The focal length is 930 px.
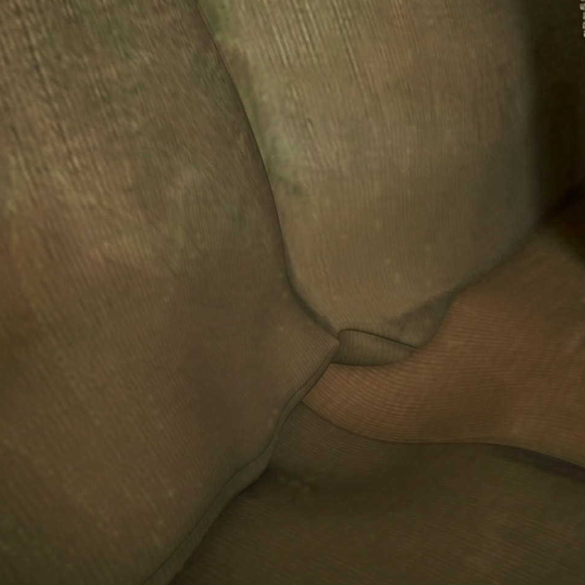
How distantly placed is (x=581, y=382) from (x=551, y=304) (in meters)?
0.096

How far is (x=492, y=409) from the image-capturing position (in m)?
0.563

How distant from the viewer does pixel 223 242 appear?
44.8cm

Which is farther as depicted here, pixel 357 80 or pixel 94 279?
pixel 357 80

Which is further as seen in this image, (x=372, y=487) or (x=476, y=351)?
(x=476, y=351)

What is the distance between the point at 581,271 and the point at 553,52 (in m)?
0.186

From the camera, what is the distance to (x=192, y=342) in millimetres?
405

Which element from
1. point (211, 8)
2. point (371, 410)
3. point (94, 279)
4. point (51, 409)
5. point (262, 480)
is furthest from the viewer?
point (371, 410)

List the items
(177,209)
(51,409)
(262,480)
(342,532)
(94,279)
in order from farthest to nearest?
(262,480) > (342,532) > (177,209) > (94,279) > (51,409)

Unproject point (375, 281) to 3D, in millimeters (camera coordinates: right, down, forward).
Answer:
(54, -7, 604)

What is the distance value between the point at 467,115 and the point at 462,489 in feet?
0.890

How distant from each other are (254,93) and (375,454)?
0.740 ft

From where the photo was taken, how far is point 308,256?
575 millimetres

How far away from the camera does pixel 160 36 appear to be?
1.392ft

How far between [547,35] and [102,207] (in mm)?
493

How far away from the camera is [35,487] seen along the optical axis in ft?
1.011

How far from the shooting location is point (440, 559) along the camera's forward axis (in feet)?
1.371

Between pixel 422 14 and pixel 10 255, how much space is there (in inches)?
14.52

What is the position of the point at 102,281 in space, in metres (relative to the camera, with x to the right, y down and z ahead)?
(-0.072, -0.004, 0.351)

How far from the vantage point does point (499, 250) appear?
704 mm

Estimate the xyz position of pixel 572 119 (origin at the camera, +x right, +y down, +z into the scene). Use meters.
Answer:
(0.251, -0.155, 0.832)

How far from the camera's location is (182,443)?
36.5 cm

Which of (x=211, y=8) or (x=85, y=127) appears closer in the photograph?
(x=85, y=127)
